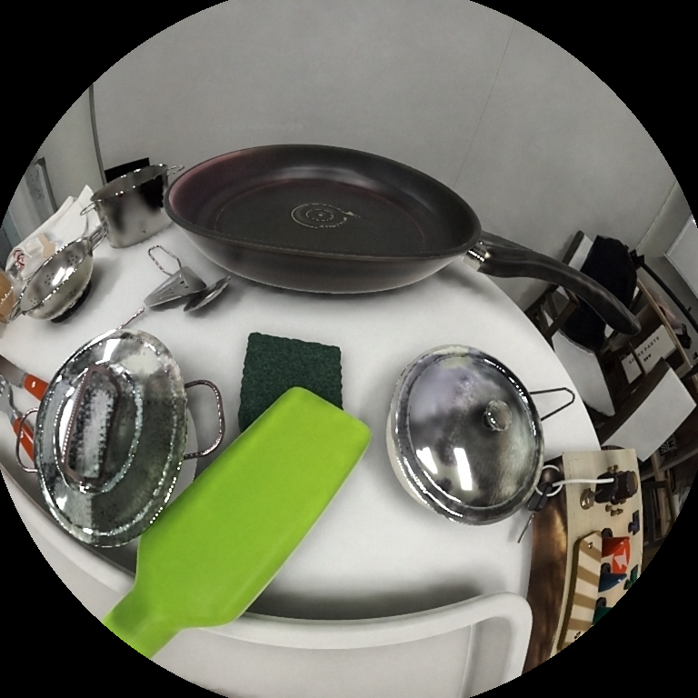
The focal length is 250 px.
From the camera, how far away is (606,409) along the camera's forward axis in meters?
0.578

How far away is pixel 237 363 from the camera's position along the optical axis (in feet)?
0.459

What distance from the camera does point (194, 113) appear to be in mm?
382

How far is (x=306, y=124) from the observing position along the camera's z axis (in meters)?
0.480

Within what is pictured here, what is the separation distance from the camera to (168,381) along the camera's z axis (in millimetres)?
83

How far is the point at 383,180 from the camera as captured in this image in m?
0.312

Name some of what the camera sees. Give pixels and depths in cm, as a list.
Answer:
- metal cookware (117, 444): 6.3 cm
- dark frying pan (334, 192): 29.4 cm
- small metal bowl (77, 275): 11.2 cm
- metal container (114, 209): 14.3 cm
- chair (613, 432): 39.6 cm

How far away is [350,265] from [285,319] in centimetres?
5.9

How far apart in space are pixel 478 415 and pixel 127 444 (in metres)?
0.151

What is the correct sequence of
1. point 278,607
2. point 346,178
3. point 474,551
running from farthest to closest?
point 346,178
point 474,551
point 278,607

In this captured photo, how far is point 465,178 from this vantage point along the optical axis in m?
0.616

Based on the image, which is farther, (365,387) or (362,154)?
(362,154)

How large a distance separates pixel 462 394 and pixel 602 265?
105.9 cm

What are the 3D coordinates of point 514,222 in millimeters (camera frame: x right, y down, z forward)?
(622, -475, 730)

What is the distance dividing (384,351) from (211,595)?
15.5 cm

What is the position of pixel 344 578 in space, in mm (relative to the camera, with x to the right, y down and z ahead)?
(-2, 107, 85)

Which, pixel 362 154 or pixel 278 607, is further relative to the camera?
pixel 362 154

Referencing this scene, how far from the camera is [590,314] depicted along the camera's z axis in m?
0.711
